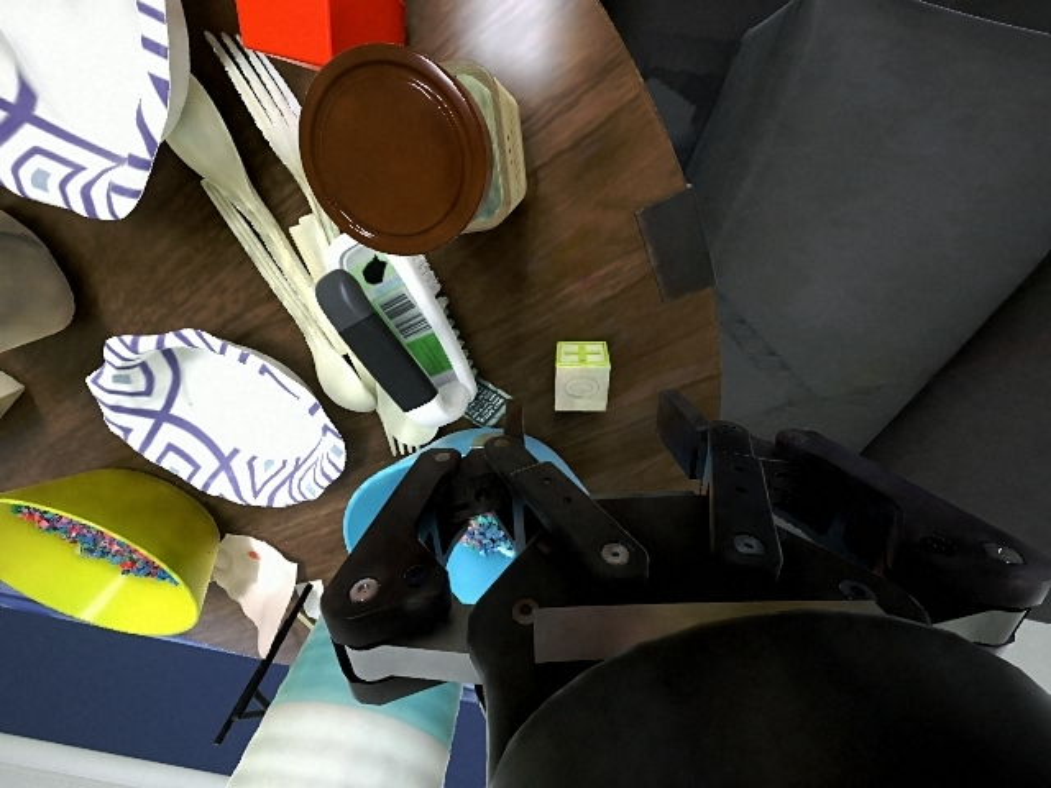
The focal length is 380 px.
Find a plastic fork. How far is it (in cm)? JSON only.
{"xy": [279, 132], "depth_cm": 16.8}
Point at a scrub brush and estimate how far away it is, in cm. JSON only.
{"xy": [409, 360], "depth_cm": 17.1}
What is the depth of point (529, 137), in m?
0.173
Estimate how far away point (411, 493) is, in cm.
10.1
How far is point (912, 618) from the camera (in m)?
0.066
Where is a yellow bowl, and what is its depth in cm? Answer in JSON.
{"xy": [104, 601], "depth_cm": 35.1}
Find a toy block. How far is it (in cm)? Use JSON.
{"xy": [577, 371], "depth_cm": 20.3}
